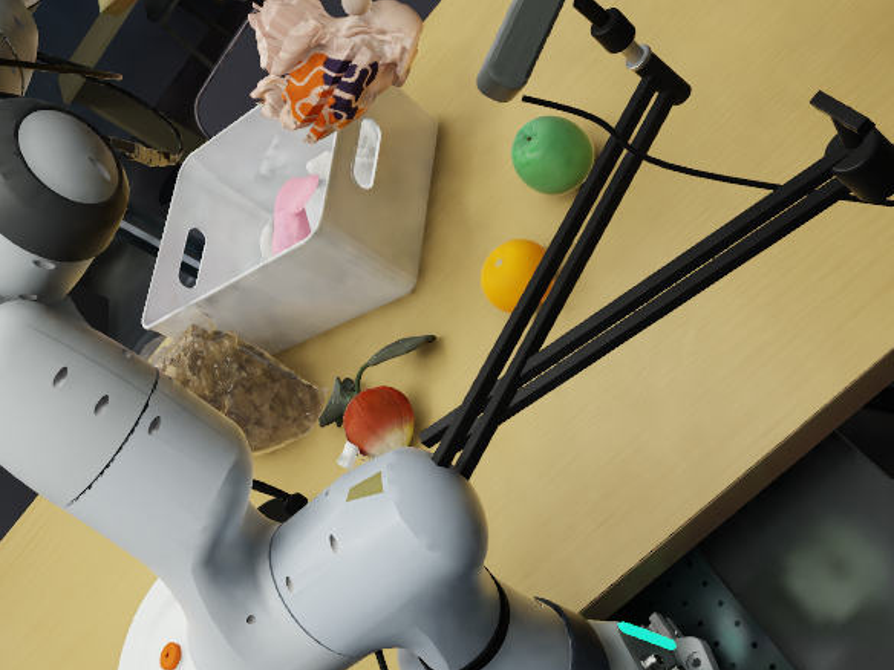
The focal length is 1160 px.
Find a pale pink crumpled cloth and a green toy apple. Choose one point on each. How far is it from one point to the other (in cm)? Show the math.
Pale pink crumpled cloth: at (337, 86), depth ≈ 116.3 cm
Green toy apple: at (553, 139), depth ≈ 116.5 cm
Difference in the image plane ≈ 22.4 cm
Depth difference = 116.5 − 116.3 = 0.2 cm
Straight-line distance = √(difference in the image plane² + depth difference²) = √(22.4² + 0.2²) = 22.4 cm
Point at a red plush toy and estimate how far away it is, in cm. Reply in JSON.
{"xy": [360, 412], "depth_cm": 123.1}
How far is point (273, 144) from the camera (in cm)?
159.0
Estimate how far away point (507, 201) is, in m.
1.293
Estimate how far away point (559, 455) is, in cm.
107.5
